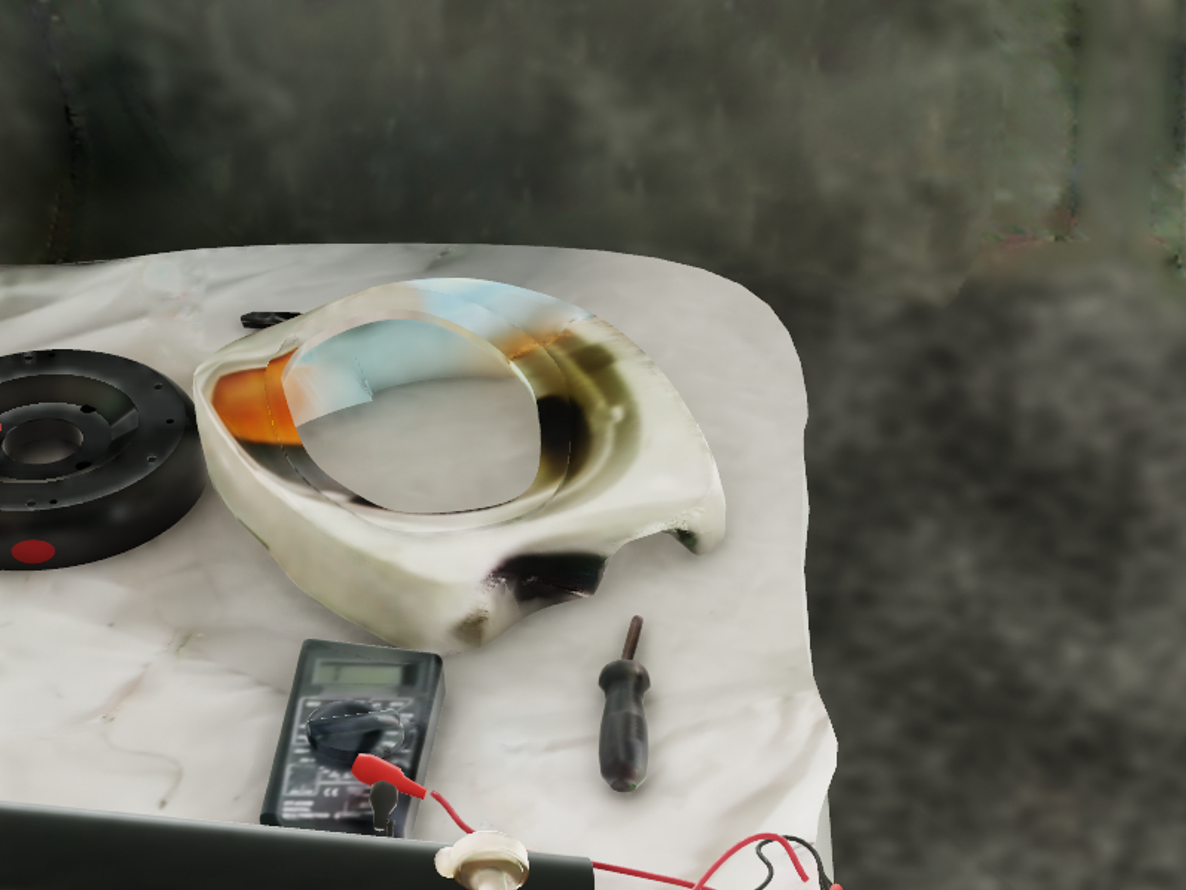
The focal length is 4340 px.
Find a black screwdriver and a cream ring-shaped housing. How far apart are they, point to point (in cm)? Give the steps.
Black screwdriver: pixel (620, 679), depth ≈ 206.2 cm
Cream ring-shaped housing: pixel (639, 427), depth ≈ 218.4 cm
Difference in the image plane ≈ 12.8 cm
Depth difference = 218.4 − 206.2 = 12.2 cm
Distance = √(difference in the image plane² + depth difference²) = √(12.8² + 12.2²) = 17.7 cm
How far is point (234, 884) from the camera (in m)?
1.857
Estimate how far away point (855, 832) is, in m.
2.782
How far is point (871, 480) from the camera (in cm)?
261.0
